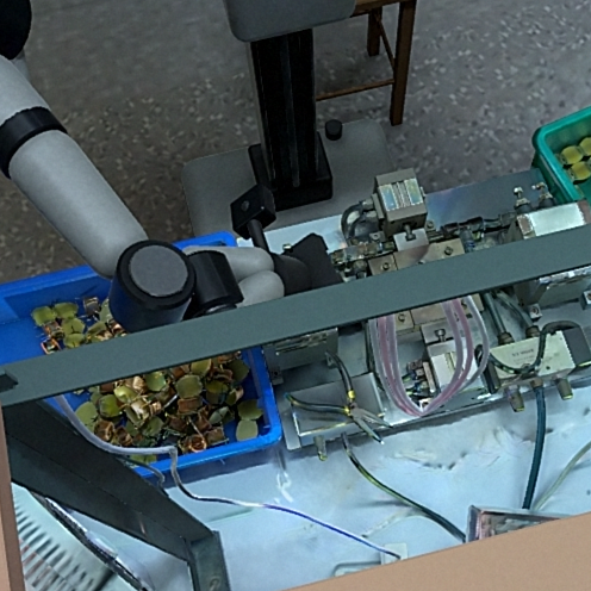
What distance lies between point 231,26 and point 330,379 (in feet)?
1.556

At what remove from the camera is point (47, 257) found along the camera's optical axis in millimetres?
1926

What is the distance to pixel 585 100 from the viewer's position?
79.87 inches

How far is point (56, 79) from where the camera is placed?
212.9 centimetres

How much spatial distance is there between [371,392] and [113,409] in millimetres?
324

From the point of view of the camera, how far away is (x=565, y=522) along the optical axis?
31.0cm

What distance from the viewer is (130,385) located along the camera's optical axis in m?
0.957

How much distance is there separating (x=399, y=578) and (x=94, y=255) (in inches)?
16.11

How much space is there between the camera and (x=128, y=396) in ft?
3.146

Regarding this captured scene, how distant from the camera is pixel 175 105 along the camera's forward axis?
2.080 meters

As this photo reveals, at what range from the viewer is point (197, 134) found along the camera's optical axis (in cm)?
204.4

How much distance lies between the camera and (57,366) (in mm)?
389

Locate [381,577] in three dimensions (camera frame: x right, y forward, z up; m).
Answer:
(0.035, 0.305, -0.115)

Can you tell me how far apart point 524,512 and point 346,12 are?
2.208 feet

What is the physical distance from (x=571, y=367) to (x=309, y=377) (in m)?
0.322

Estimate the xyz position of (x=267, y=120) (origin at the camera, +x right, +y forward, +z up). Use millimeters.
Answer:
(-49, 1427, 306)

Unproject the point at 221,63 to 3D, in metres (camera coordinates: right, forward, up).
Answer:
(-0.194, 2.124, 0.600)
